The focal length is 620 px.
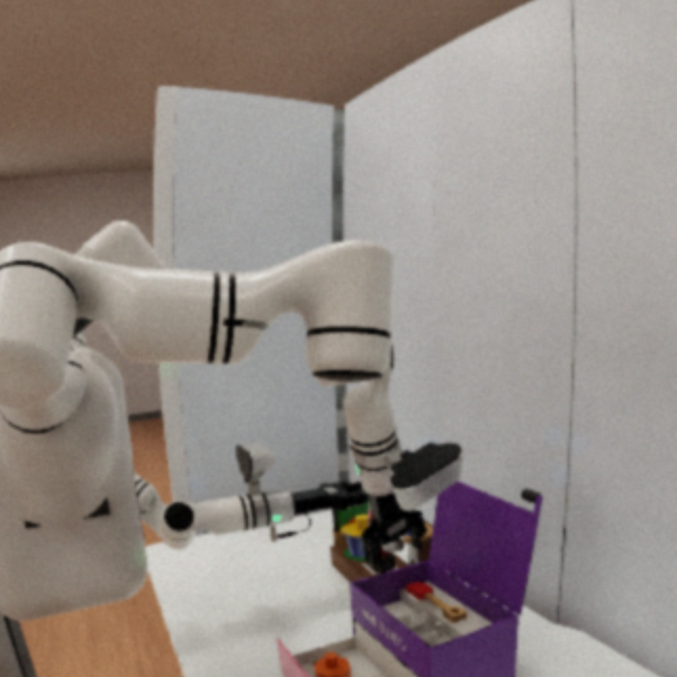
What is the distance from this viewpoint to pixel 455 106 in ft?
3.75

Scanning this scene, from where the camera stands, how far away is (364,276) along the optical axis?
1.551 ft

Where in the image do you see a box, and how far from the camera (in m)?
[465,665], 0.678 m

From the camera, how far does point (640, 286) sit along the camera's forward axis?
2.499ft

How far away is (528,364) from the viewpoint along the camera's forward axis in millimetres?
980

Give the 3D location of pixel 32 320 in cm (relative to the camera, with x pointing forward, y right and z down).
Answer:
(38.6, -20.6, -2.0)

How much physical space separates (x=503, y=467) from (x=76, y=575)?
74.7 cm

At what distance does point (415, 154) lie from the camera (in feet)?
4.22

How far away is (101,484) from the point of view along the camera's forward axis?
0.56 m

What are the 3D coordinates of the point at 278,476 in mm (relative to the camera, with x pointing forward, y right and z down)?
(1585, -161, 354)

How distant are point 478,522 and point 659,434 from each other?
28.0cm

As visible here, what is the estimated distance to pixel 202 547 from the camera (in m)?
1.30

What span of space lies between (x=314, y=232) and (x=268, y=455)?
0.81 metres

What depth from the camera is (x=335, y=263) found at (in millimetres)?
470

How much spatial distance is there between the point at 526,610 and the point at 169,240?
3.590 ft
